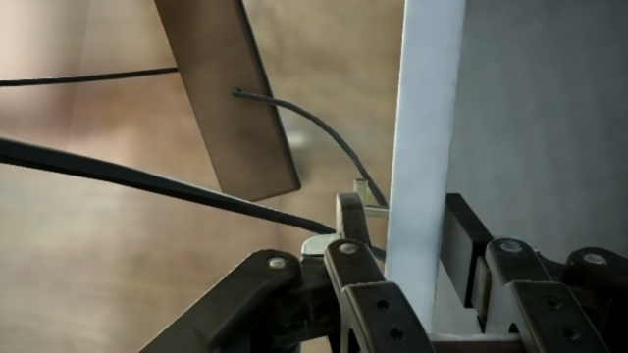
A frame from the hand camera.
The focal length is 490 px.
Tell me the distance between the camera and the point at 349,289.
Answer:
~9.9cm
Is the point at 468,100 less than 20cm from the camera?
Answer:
No
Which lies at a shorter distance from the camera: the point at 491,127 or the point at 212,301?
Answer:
The point at 212,301
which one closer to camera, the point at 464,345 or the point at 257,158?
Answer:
The point at 464,345
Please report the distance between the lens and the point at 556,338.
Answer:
~8.5cm
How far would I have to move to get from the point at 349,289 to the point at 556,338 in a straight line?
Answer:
~3.8cm
